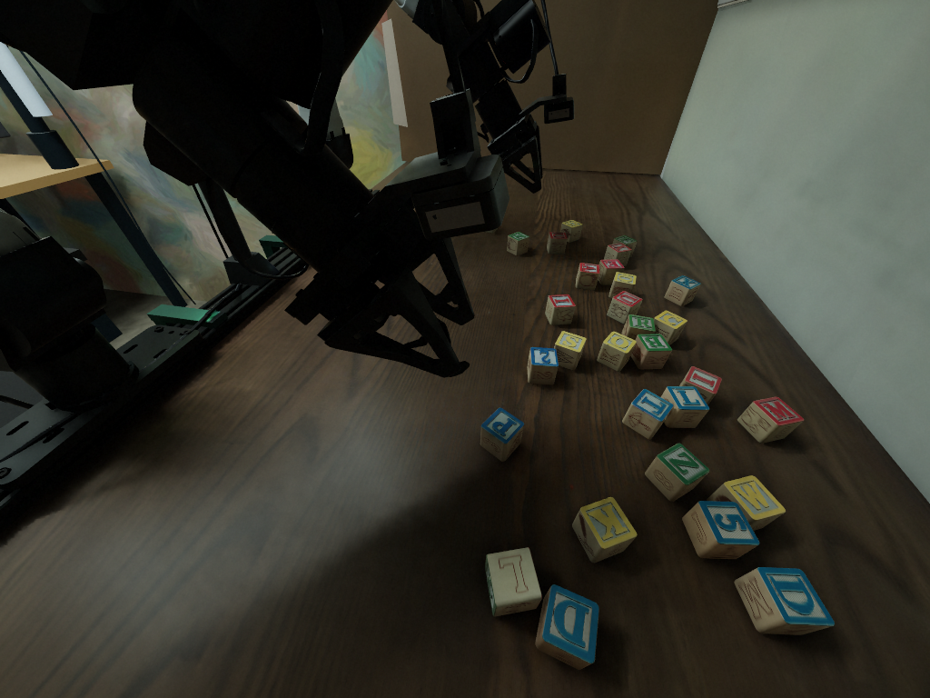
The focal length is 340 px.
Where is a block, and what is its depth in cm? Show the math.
Pixel: (725, 531)
Opposite edges: (693, 544), (743, 515)
Size in the image = sqrt((743 - 693)**2 + (544 - 515)**2) = 58 px
Real size ~ 4.2 cm
Distance = focal length * real size / size in the image = 340 * 4.2 / 58 = 24.6 cm
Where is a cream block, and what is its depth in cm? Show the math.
Pixel: (506, 593)
Opposite edges: (487, 586), (537, 577)
Size in the image = sqrt((537 - 487)**2 + (586 - 577)**2) = 51 px
Real size ~ 3.5 cm
Distance = focal length * real size / size in the image = 340 * 3.5 / 51 = 23.3 cm
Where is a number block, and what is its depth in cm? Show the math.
Pixel: (539, 369)
Opposite edges: (541, 384), (544, 348)
Size in the image = sqrt((544 - 541)**2 + (384 - 348)**2) = 36 px
Real size ~ 4.1 cm
Distance = focal length * real size / size in the image = 340 * 4.1 / 36 = 38.7 cm
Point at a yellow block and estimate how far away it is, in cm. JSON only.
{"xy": [759, 513], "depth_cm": 25.1}
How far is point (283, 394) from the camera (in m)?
0.377
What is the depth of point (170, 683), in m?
0.206
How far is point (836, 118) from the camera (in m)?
0.428
